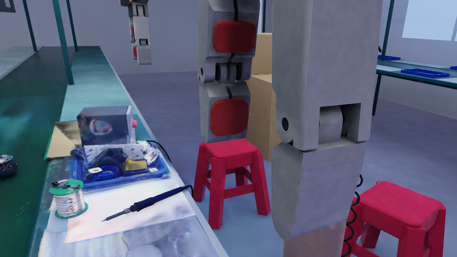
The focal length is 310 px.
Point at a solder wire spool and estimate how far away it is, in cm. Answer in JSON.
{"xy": [65, 193], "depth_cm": 67.2}
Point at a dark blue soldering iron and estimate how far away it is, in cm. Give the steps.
Pixel: (143, 204)
Endpoints: (107, 220), (181, 186)
Apparent size = sqrt((181 - 107)**2 + (220 - 186)**2) = 81 px
Actual size ~ 19.2 cm
Depth = focal length * actual size / apparent size = 310 * 19.2 / 81 = 73.5 cm
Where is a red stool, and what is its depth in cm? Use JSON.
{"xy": [399, 206], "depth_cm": 132.8}
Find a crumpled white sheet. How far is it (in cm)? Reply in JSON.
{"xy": [149, 155], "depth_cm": 96.5}
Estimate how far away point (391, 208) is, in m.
1.31
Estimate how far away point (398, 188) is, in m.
1.47
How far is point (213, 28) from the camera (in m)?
0.21
